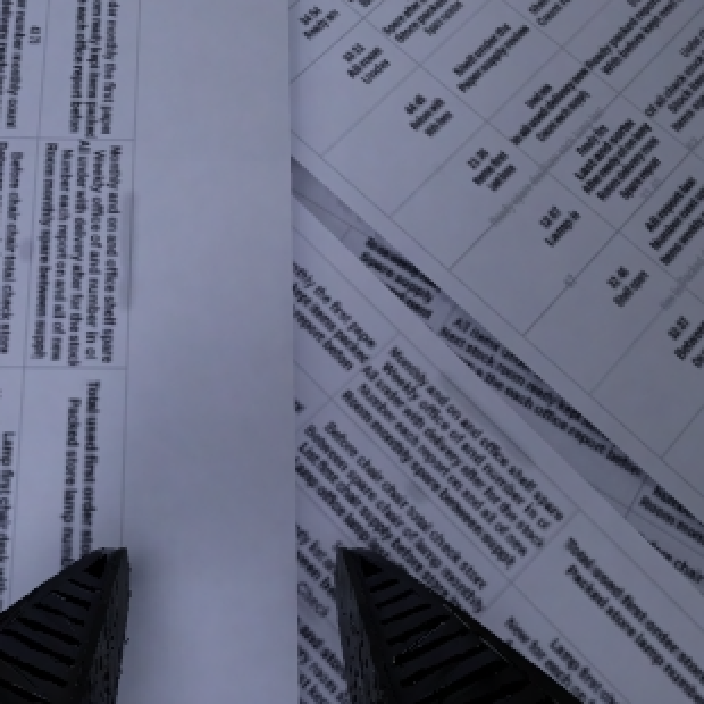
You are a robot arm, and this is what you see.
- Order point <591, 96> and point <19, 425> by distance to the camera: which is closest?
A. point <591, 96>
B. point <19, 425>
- B. point <19, 425>
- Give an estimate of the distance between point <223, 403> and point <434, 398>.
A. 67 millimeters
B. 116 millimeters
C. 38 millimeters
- C. 38 millimeters
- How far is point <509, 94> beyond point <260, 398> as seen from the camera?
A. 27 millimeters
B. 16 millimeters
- A. 27 millimeters
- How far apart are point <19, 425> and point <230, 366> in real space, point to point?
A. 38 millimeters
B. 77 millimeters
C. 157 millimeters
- A. 38 millimeters
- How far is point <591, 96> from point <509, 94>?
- 17 millimeters
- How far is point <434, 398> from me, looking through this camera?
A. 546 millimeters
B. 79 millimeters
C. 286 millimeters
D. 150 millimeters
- D. 150 millimeters
